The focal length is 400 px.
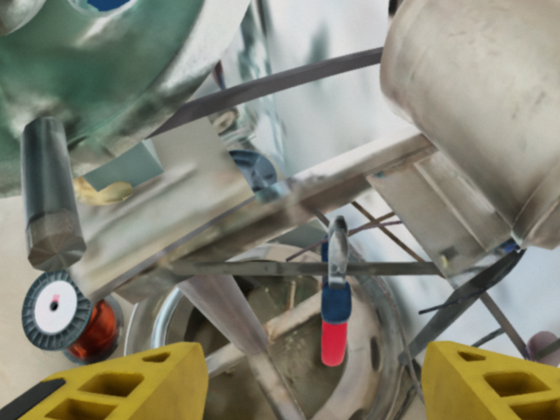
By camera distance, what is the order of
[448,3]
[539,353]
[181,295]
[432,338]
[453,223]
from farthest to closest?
1. [181,295]
2. [432,338]
3. [539,353]
4. [453,223]
5. [448,3]

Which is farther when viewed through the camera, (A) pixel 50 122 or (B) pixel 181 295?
(B) pixel 181 295

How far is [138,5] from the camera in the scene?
0.542 feet

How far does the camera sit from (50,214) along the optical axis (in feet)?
0.43

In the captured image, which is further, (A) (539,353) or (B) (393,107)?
(A) (539,353)

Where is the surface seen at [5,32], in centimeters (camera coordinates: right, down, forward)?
(-11.0, -7.4, 12.6)

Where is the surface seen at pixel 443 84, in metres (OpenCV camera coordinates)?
(0.087, -0.069, 0.197)

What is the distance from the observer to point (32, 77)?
163mm

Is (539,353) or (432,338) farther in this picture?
(432,338)

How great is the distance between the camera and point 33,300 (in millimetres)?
1039

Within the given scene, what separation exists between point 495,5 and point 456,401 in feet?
0.63

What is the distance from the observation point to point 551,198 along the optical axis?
15.4 cm

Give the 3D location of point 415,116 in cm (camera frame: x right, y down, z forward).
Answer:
(8.4, -5.9, 23.7)

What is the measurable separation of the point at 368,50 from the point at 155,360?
0.26 meters

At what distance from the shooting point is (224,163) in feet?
1.01

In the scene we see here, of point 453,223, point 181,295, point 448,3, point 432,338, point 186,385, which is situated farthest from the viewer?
point 181,295

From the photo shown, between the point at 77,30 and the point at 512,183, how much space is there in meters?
0.22

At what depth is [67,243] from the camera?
0.434 ft

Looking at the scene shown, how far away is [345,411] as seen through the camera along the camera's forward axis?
2.327 ft

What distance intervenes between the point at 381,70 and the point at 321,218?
121mm

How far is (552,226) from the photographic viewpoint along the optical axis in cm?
16.8

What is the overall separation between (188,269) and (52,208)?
0.14 meters

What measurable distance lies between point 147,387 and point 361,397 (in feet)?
2.56
